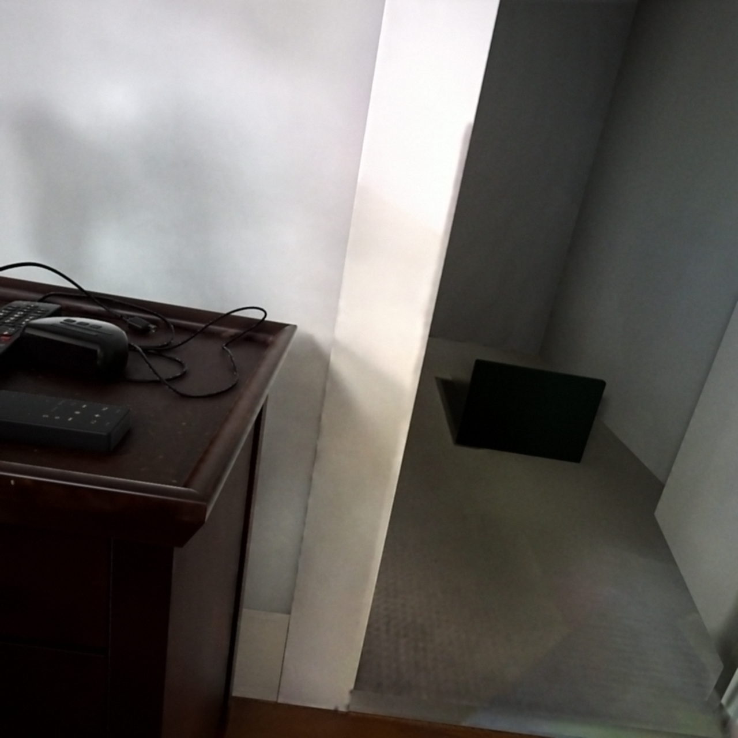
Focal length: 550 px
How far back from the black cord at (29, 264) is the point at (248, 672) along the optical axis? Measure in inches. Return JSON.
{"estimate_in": 14.6}
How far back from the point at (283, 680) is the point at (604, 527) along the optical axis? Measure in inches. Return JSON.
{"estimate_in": 29.7}
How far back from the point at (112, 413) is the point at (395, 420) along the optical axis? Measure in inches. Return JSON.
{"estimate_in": 14.6}
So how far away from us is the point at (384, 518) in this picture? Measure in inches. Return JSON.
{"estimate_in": 33.3}
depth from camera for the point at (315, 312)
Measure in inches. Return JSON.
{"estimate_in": 30.0}
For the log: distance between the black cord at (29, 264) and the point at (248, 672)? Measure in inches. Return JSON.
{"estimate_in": 29.9}
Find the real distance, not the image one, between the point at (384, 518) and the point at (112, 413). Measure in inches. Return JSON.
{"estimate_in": 20.3}
